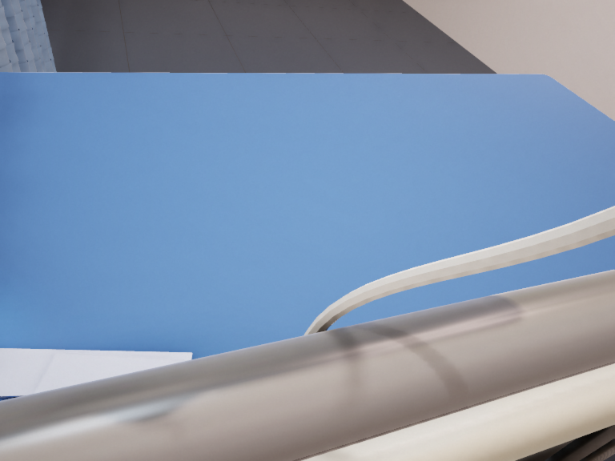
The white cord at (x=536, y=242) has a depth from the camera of 10.7 centimetres.
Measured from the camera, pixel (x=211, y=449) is 12.4 centimetres away.
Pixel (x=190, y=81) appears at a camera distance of 78.1 centimetres.
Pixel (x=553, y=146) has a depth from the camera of 82.8 centimetres.
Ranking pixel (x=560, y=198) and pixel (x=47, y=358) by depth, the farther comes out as pixel (x=560, y=198).
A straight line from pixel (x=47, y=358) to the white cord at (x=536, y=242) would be 40.6 centimetres long.
